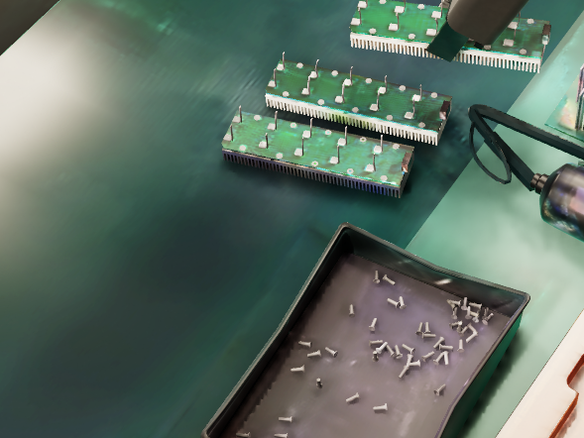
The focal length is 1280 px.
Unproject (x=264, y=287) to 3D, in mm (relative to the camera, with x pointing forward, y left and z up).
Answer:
(1060, 23, -57)

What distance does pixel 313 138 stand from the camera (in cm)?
112.5

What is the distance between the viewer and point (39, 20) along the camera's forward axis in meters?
1.27

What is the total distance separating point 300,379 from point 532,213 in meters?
0.25

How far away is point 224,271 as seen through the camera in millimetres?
1074

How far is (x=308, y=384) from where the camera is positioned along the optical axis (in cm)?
99.7

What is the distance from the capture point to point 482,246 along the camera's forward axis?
1065 mm

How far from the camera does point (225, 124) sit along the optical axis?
46.10 inches

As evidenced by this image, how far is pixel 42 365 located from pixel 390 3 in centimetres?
42.1

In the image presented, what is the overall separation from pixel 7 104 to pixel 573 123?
520 mm

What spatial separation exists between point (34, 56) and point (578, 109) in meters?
0.52

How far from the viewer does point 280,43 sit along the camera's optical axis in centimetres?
122.7

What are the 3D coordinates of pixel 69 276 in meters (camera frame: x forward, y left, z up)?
(1.084, 0.185, -0.049)

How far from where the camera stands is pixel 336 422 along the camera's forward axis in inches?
38.41

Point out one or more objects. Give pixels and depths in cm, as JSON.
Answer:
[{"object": "black screwdriver cable", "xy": [488, 112], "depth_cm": 109.4}, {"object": "green circuit board", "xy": [377, 27], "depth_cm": 108.9}, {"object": "dark screw tray", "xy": [424, 437], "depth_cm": 96.2}]
